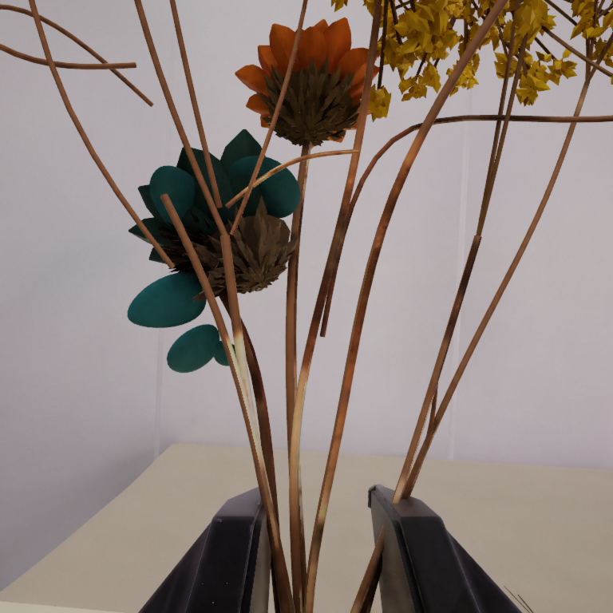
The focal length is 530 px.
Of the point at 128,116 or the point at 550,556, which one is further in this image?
the point at 128,116

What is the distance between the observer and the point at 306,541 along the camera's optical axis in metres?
0.478

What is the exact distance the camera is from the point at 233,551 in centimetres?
7.0

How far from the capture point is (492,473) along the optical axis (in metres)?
0.677

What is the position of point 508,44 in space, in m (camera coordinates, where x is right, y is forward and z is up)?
(0.051, 0.134, 0.067)

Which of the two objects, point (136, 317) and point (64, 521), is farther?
point (64, 521)

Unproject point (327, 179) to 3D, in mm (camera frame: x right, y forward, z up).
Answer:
(30, 736, 177)

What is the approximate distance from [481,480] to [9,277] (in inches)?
28.36

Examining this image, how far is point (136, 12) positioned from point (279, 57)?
0.779 m

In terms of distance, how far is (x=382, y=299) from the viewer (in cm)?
73.4

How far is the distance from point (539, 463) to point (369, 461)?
0.234 m

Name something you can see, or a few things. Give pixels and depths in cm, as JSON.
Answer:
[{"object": "flower bouquet", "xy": [196, 215], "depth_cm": 10.0}]

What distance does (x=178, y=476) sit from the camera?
0.633 m

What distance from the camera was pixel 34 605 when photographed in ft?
1.215

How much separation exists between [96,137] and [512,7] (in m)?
0.760

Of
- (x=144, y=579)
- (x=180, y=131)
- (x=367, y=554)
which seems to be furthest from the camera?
(x=367, y=554)

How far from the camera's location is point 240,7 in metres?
0.740

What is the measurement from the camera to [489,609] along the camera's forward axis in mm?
68
